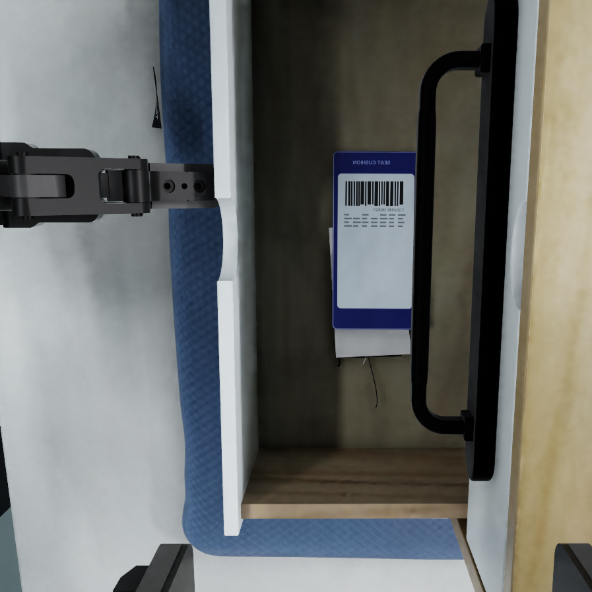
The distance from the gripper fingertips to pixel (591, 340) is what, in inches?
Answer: 5.1 inches
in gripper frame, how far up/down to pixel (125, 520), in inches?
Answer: 6.1 inches down
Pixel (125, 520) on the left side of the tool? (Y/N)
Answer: Y
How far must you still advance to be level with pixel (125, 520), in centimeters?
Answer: 34.1 centimeters
